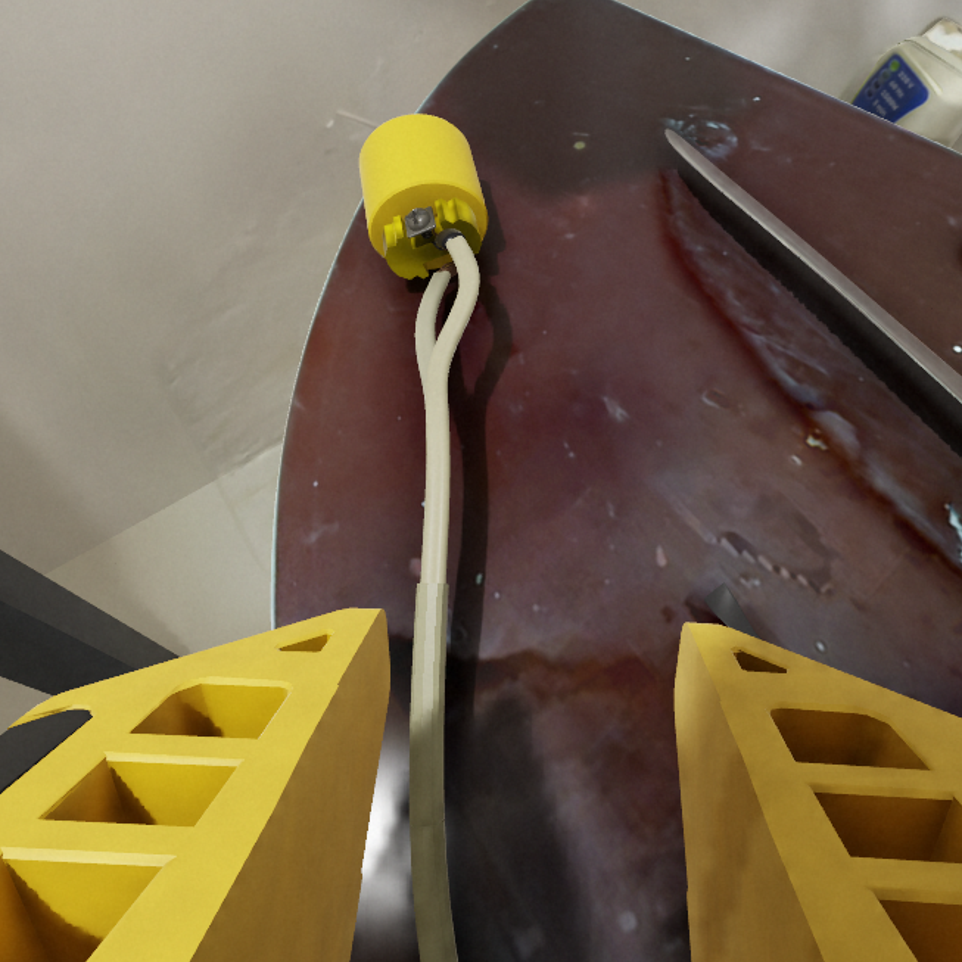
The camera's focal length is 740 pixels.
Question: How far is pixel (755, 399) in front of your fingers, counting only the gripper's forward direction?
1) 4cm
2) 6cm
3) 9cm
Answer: 3) 9cm

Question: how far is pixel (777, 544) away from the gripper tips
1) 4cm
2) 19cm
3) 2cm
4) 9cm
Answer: 4) 9cm

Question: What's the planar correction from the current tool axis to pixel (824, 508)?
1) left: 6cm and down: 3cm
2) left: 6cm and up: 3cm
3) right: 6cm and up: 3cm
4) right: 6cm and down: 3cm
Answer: 4) right: 6cm and down: 3cm

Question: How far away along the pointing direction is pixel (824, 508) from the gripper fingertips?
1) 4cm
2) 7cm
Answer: 2) 7cm

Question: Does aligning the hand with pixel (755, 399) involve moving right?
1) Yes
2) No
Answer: 1) Yes

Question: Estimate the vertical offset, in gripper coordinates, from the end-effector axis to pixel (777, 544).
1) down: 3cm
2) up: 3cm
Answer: 1) down: 3cm

